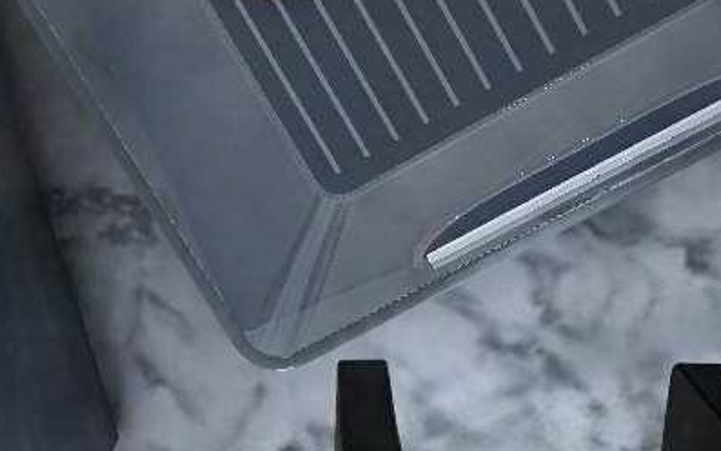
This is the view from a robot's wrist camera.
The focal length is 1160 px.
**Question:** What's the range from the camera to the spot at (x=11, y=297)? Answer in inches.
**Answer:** 13.0 inches

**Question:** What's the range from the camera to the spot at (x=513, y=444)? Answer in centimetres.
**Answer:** 39.4 centimetres

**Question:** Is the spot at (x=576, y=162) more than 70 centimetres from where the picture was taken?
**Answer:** No

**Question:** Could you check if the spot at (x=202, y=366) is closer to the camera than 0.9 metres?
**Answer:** Yes

